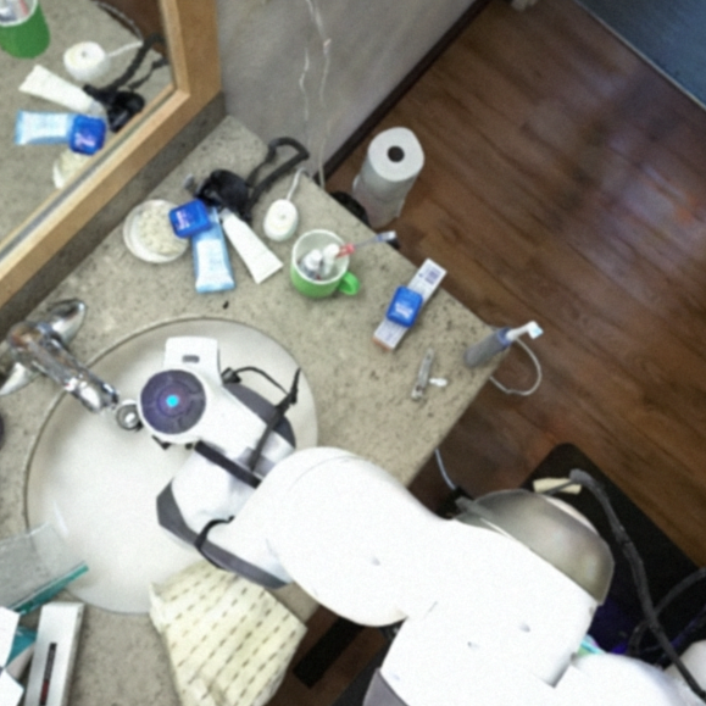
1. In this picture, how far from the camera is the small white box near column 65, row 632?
34.3 in
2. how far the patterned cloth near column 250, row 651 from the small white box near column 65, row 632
8.9 in
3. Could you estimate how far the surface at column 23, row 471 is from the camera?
37.0 in
